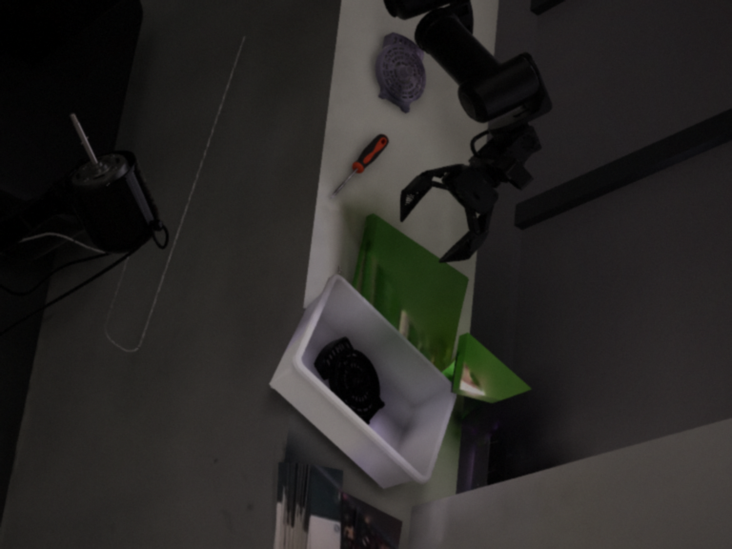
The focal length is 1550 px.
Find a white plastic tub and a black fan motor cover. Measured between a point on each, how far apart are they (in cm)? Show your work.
White plastic tub: pixel (425, 395), depth ≈ 265.5 cm
Black fan motor cover: pixel (356, 382), depth ≈ 256.3 cm
Offset in the image plane ≈ 12.0 cm
Depth offset = 265.5 - 256.3 = 9.2 cm
Straight-line distance = √(offset in the image plane² + depth offset²) = √(12.0² + 9.2²) = 15.1 cm
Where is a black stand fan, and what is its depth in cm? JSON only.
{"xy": [93, 197], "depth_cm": 214.7}
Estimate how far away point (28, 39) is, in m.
3.044
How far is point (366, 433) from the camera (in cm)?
243.7
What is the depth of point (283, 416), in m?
2.516
